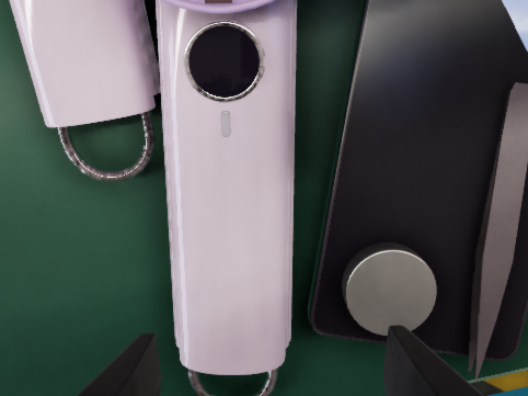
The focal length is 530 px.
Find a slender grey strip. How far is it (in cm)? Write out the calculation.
Position in the image: (509, 156)
Edge pixels: (475, 378), (521, 83)
Size in pixels = sqrt((521 - 475)**2 + (378 - 83)**2) = 299 px
Physical size ~ 10.0 cm
Depth = focal length * physical size / size in pixels = 530 * 10.0 / 299 = 17.7 cm
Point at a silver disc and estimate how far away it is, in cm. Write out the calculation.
Position in the image: (381, 283)
Edge pixels: (343, 296), (434, 279)
Size in pixels = sqrt((434 - 343)**2 + (296 - 279)**2) = 93 px
Physical size ~ 3.1 cm
Depth = focal length * physical size / size in pixels = 530 * 3.1 / 93 = 17.7 cm
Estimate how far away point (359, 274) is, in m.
0.17
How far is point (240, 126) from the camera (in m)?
0.15
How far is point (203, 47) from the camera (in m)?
0.14
